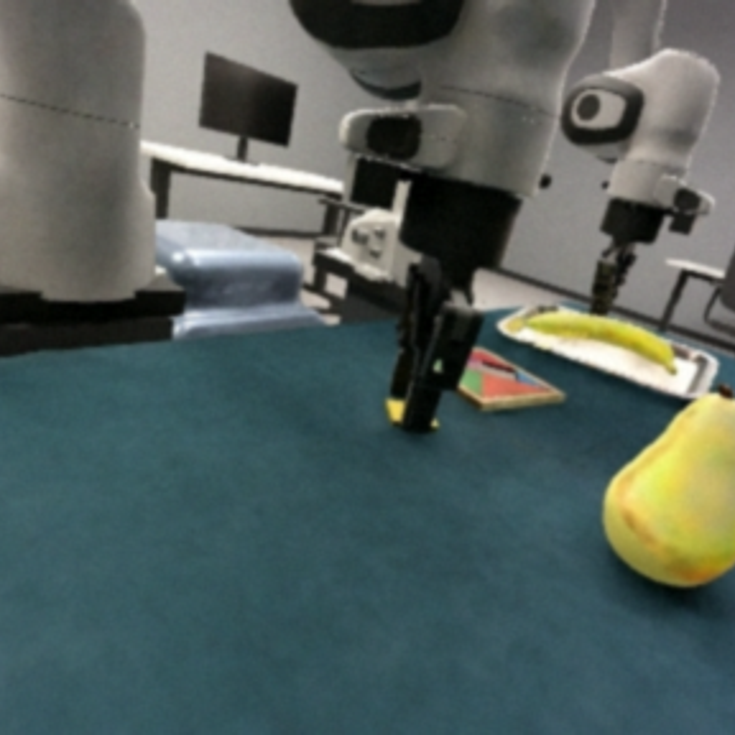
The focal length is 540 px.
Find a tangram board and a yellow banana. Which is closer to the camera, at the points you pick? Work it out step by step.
Tangram board: pixel (465, 396), depth ≈ 47.2 cm
Yellow banana: pixel (641, 340), depth ≈ 69.9 cm
Comparison: 47.2 < 69.9
Closer to the camera: tangram board
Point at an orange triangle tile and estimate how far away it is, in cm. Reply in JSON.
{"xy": [514, 389], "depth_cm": 50.7}
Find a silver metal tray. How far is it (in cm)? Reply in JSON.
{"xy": [590, 356], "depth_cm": 69.6}
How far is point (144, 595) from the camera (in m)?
0.209
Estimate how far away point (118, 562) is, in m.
0.221
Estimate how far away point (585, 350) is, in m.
0.709
